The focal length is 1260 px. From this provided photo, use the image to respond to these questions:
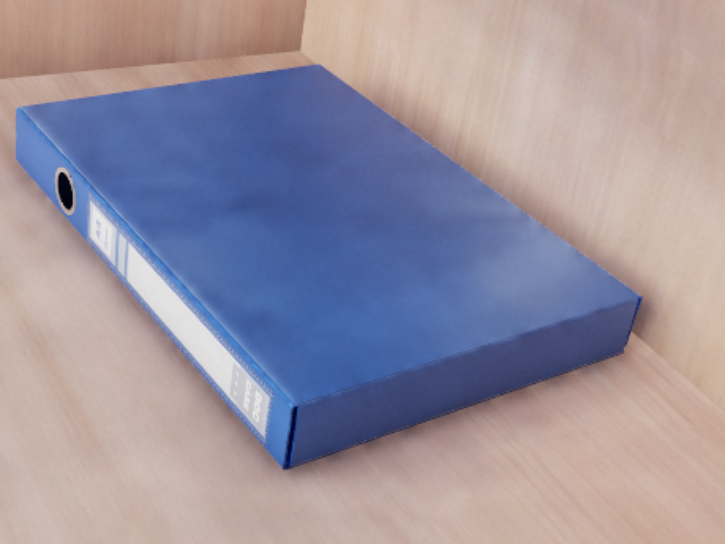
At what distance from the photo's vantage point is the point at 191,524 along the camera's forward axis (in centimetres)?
53.7

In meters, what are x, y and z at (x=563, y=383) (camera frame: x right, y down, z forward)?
(0.105, 0.058, 0.663)

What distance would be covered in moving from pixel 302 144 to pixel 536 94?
0.145 m

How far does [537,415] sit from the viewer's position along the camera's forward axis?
637mm

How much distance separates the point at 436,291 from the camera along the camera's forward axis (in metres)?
0.648

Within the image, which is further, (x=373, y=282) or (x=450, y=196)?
(x=450, y=196)

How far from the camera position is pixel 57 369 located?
61.2 centimetres

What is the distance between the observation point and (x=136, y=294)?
664 mm

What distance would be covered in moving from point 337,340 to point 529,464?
0.359 ft

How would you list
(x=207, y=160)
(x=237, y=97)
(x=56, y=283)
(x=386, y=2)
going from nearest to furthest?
(x=56, y=283) < (x=207, y=160) < (x=237, y=97) < (x=386, y=2)

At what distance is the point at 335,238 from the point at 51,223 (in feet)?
0.562

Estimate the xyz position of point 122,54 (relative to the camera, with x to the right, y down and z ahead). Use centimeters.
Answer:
(-17.6, -15.9, 91.4)

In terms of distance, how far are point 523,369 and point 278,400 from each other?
145 millimetres

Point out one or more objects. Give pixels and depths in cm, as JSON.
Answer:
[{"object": "blue folder", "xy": [234, 223], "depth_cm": 67.7}]

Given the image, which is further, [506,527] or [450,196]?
[450,196]

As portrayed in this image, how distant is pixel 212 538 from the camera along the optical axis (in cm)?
53.2

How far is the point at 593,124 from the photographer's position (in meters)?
0.714

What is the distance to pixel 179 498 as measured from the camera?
0.549 meters
